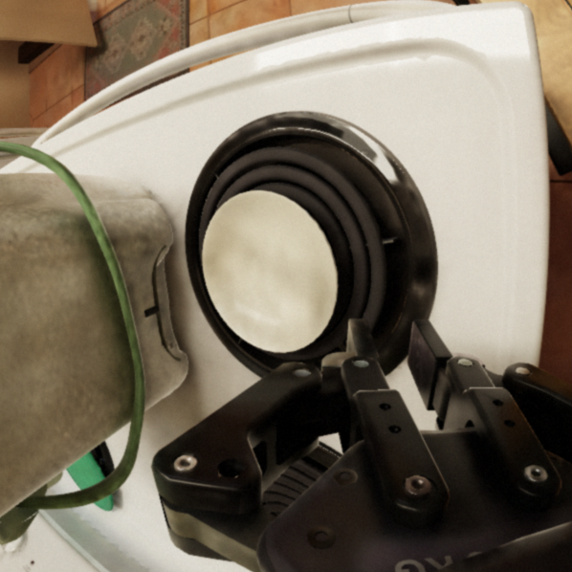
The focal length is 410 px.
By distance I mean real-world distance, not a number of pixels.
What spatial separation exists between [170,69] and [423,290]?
34.1 centimetres

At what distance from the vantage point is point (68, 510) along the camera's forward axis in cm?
60.7

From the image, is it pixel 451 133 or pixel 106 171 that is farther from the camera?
pixel 106 171

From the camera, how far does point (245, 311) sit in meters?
0.276

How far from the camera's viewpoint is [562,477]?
0.229 ft

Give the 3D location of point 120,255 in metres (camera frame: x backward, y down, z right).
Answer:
(-0.278, -0.022, -0.118)

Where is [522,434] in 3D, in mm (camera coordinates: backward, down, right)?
(-76, 33, 52)

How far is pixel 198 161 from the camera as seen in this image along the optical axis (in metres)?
0.293

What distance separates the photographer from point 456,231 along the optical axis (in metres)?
0.206

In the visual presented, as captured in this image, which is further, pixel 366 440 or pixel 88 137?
pixel 88 137

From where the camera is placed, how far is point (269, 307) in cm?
26.9

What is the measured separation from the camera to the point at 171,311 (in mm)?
352

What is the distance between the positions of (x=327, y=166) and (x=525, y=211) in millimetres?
110

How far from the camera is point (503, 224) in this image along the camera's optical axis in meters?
0.190

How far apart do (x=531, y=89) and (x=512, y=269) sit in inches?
3.65

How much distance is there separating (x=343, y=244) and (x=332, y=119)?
0.242ft

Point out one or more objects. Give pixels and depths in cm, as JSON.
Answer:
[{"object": "small white dish", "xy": [282, 288], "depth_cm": 26.1}]

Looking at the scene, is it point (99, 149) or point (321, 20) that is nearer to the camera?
point (321, 20)
